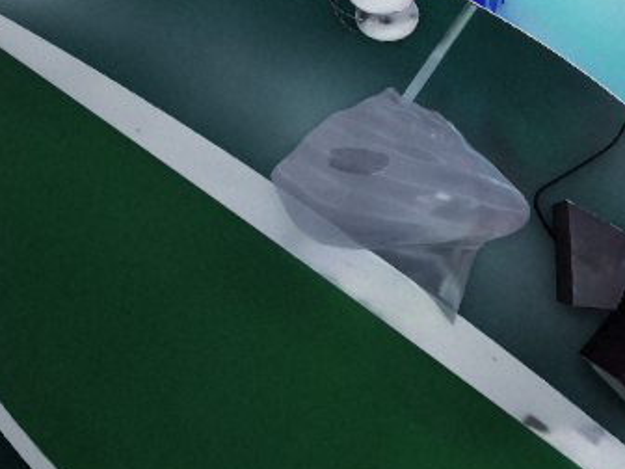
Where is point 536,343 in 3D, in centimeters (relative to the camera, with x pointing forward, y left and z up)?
(39.4, -22.8, -10.5)

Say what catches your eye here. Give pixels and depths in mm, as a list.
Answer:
- white solder spool (376, 6): 386 mm
- translucent bag (356, 198): 408 mm
- dark power supply (592, 257): 340 mm

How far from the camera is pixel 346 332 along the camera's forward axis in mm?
440

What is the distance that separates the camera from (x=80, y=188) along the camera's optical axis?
0.534m

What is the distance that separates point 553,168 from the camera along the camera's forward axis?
0.398 metres

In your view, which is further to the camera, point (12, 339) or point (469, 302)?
point (12, 339)

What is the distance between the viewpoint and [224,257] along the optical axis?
47.6 cm

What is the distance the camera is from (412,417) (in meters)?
0.419

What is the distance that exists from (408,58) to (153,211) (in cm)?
33.8

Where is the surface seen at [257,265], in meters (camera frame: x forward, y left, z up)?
(0.466, 0.059, -0.033)

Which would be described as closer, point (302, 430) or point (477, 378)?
point (477, 378)

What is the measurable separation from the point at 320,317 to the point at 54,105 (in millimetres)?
495

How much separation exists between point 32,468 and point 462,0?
0.910 metres

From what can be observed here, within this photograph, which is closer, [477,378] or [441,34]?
[477,378]

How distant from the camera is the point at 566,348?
385mm

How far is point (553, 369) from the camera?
0.387m

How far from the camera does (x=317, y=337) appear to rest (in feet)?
1.467

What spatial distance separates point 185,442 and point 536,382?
41.3 cm
